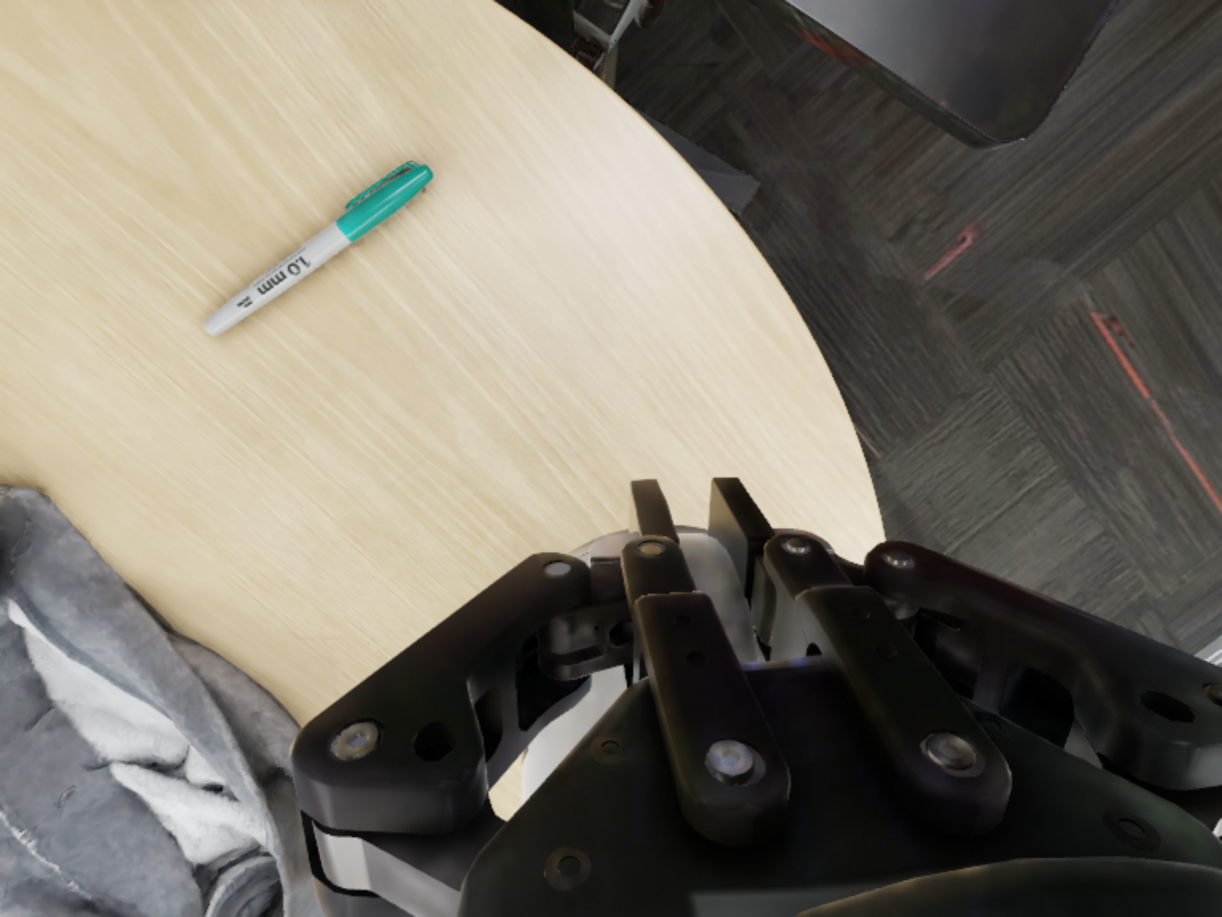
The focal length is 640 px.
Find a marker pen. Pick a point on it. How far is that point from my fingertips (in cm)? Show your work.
Where the fingertips would meet: at (683, 513), depth: about 17.2 cm
Marker pen: at (325, 250), depth: about 30.8 cm
Ahead = object depth - fingertip depth = 30.8 - 17.2 = 13.6 cm
Right of the fingertips: about -15.6 cm
Down from the fingertips: about -11.4 cm
Distance = sqrt(ahead^2 + right^2 + down^2) = sqrt(13.6^2 + (-15.6)^2 + (-11.4)^2) = 23.6 cm
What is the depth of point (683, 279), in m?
0.333
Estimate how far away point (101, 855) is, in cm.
35.5
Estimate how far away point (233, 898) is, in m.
0.360
